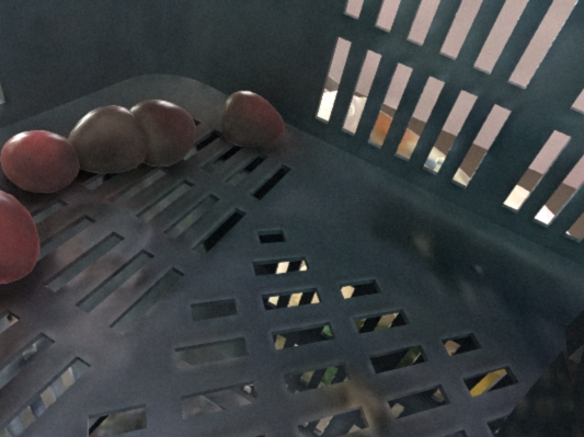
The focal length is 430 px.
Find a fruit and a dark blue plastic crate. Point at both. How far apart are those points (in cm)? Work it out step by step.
Fruit: pixel (107, 130), depth ≈ 15.6 cm
Dark blue plastic crate: pixel (359, 230), depth ≈ 18.1 cm
Gap in the image plane ≈ 10.1 cm
Depth gap = 18.1 − 15.6 = 2.5 cm
Total distance = √(gap in the image plane² + depth gap²) = √(10.1² + 2.5²) = 10.4 cm
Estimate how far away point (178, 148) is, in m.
0.17
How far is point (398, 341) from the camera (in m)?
0.15
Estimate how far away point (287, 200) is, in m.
0.18
